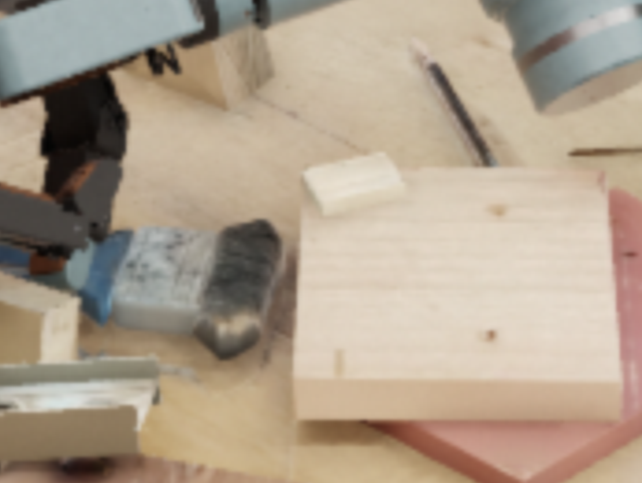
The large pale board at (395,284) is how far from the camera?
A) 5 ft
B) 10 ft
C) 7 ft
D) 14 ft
A
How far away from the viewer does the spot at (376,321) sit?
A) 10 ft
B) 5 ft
B
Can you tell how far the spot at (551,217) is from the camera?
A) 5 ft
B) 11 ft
A
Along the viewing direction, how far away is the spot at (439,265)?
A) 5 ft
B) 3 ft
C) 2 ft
A
